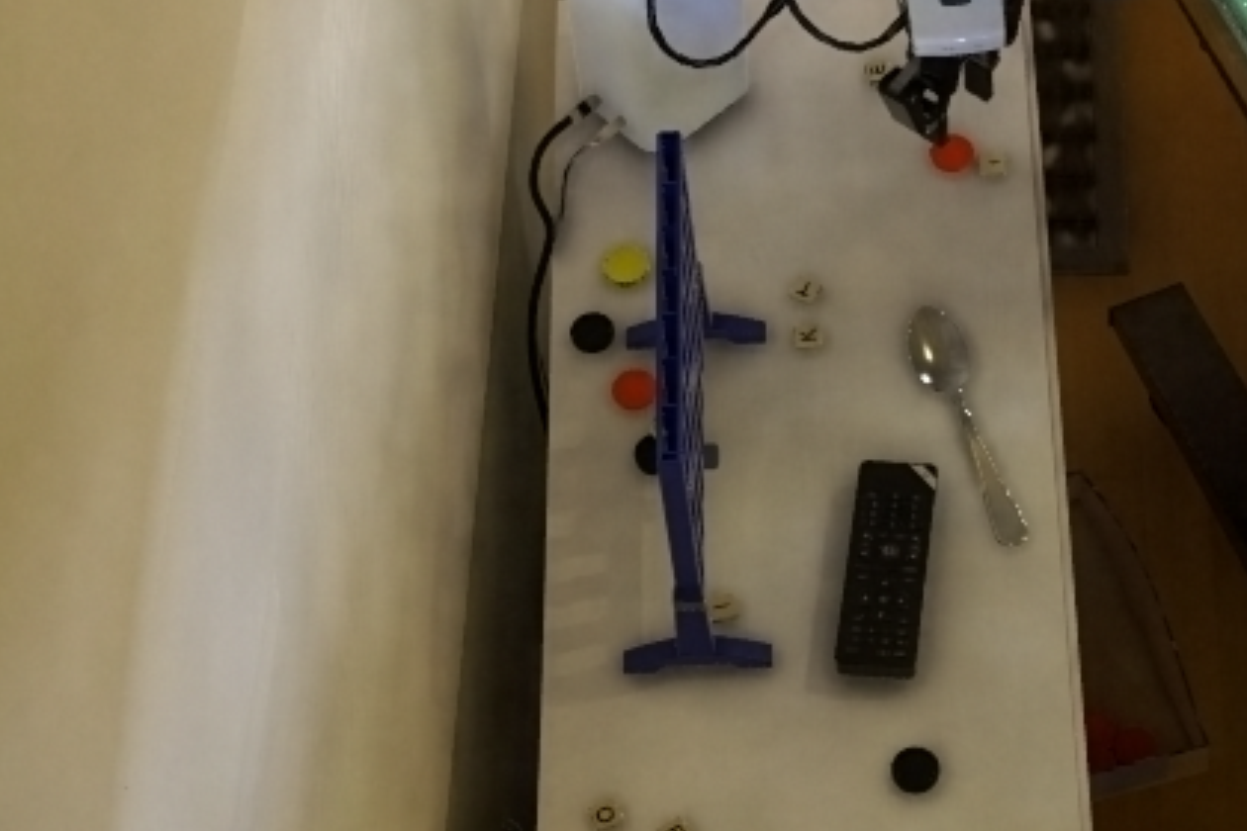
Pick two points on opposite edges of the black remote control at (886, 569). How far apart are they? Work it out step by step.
Real size ≈ 5.4 cm
Opposite edges: (846, 565), (925, 574)
Apparent size = √((925 - 846)² + (574 - 565)²) = 80 px
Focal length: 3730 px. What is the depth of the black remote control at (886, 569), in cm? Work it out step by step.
Depth = focal length × real size / apparent size = 3730 × 5.4 / 80 = 251.8 cm
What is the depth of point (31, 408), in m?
1.401
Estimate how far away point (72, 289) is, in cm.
146.7
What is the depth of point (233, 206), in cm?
178.5
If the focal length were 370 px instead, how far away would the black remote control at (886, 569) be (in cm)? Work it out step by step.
Depth = focal length × real size / apparent size = 370 × 5.4 / 80 = 25.0 cm
